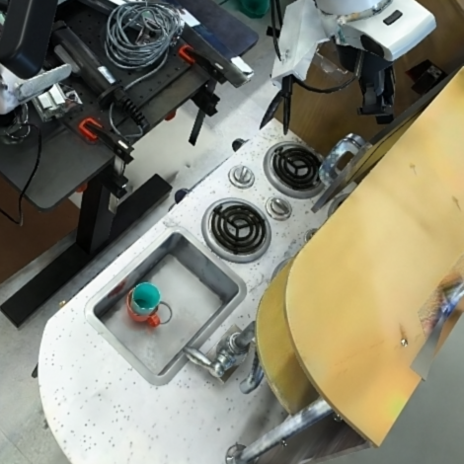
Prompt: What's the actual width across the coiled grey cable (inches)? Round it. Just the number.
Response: 5

